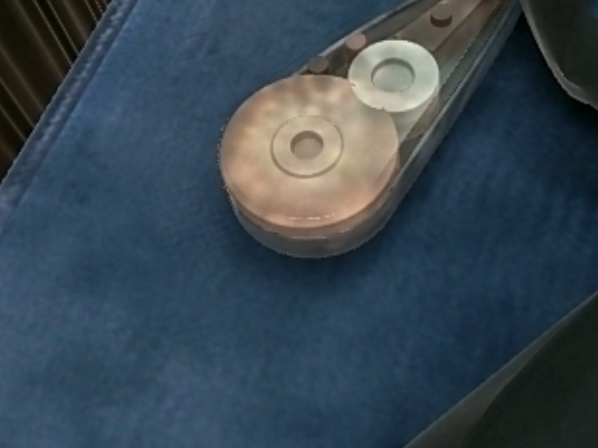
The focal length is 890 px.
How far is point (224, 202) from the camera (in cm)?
18.1
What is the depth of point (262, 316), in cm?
16.7
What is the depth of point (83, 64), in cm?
20.9
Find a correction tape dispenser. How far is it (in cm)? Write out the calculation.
Location: (402, 91)
Edge pixels: (329, 31), (430, 159)
Span in the image = sqrt((430 - 329)^2 + (159 - 31)^2) = 163 px
True span ≈ 3.2 cm
Distance from the camera = focal length * true span / span in the image = 890 * 3.2 / 163 = 17.5 cm
